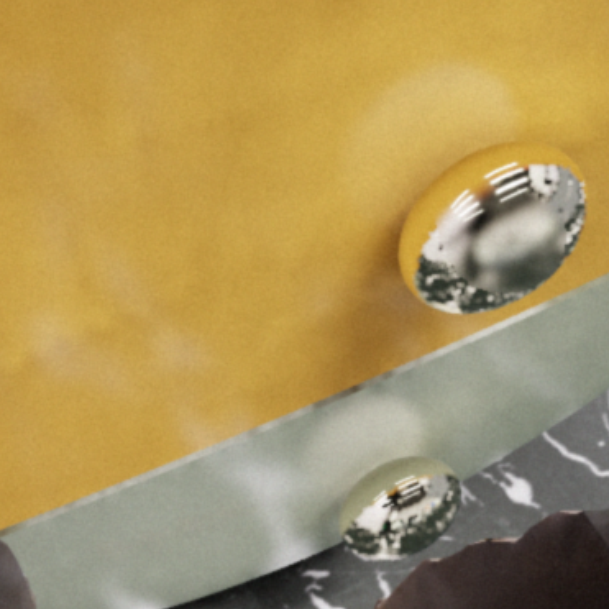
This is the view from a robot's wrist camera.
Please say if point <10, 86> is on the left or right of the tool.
left
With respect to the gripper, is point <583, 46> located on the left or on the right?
right
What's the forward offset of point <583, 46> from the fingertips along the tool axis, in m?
roughly 0.047 metres
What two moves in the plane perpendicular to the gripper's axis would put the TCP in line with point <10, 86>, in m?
0.016 metres left and 0.038 metres up
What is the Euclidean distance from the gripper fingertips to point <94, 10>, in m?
roughly 0.047 metres
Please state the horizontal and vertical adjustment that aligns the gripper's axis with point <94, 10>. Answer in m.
0.009 metres left and 0.044 metres up
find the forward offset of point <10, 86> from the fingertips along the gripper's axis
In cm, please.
roughly 1.5 centimetres
